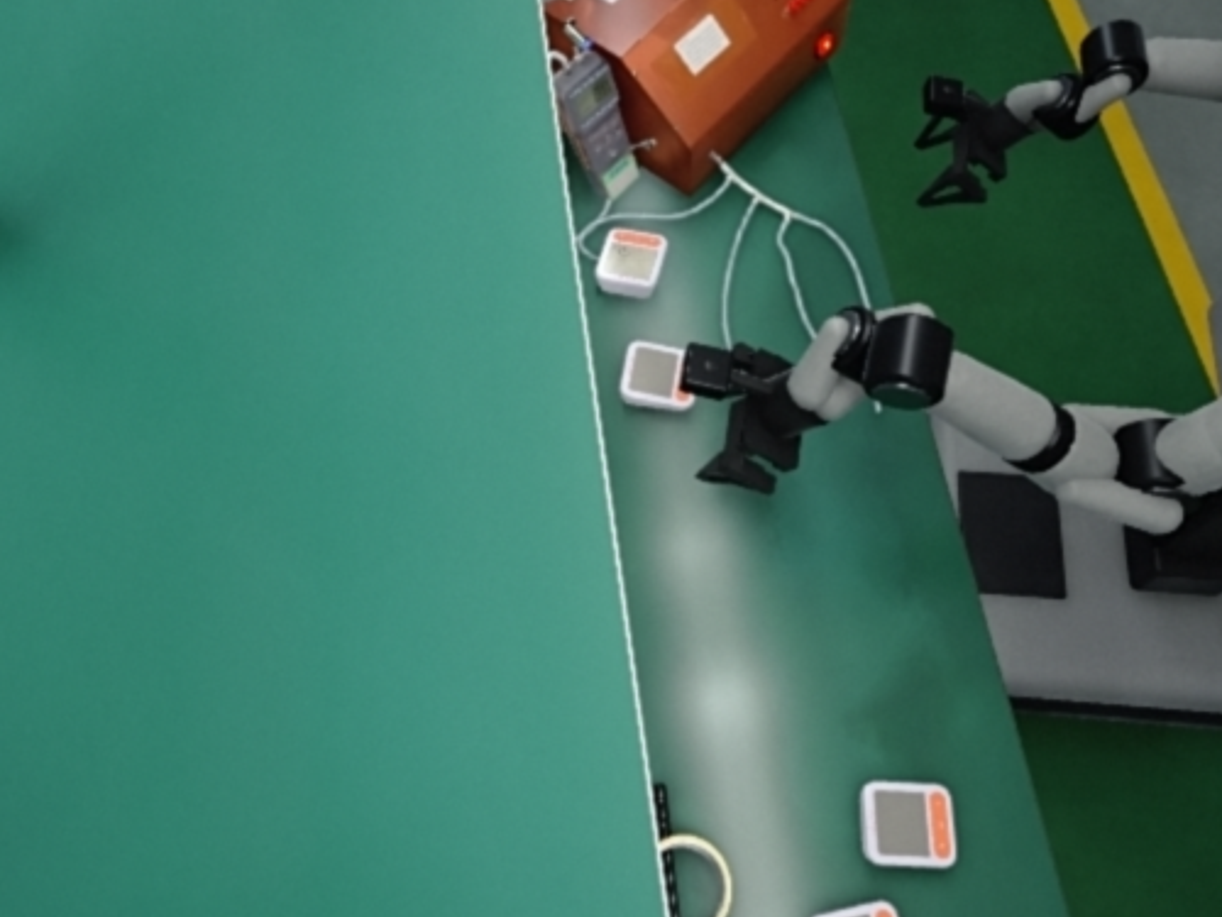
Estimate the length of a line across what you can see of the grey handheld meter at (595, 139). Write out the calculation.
Real span ≈ 16.4 cm
Endpoints: (574, 58), (611, 199)
Span in pixels = sqrt((611 - 574)^2 + (199 - 58)^2) = 146 px
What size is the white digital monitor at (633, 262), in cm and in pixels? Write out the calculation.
Real span ≈ 7.0 cm
Endpoints: (599, 256), (659, 268)
Span in pixels = sqrt((659 - 599)^2 + (268 - 256)^2) = 61 px
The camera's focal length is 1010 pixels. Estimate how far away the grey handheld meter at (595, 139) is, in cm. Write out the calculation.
Distance from the camera = focal length * real span / span in pixels = 1010 * 16.4 / 146 = 113.5 cm
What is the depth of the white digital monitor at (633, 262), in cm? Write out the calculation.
Distance from the camera = focal length * real span / span in pixels = 1010 * 7.0 / 61 = 115.9 cm
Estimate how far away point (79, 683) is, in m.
0.426
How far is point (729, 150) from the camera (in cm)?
120.4
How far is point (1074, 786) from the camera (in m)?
1.599
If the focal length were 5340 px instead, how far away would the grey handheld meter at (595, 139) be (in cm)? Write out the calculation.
Distance from the camera = focal length * real span / span in pixels = 5340 * 16.4 / 146 = 599.8 cm
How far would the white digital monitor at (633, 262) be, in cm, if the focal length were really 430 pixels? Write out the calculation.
Distance from the camera = focal length * real span / span in pixels = 430 * 7.0 / 61 = 49.3 cm
